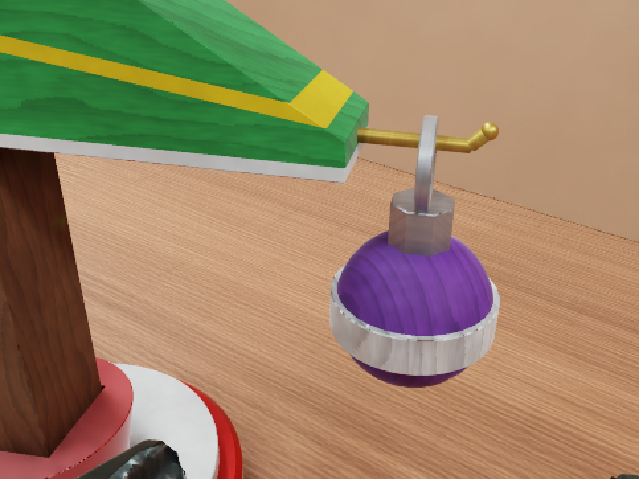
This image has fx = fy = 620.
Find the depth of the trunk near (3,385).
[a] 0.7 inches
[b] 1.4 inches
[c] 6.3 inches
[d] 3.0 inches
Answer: c
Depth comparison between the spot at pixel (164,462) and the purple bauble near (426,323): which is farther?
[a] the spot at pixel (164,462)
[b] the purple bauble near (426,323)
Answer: b
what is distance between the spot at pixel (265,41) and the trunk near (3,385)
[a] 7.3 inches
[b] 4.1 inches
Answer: b
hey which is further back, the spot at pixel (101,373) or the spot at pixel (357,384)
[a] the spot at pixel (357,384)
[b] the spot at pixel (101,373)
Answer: a
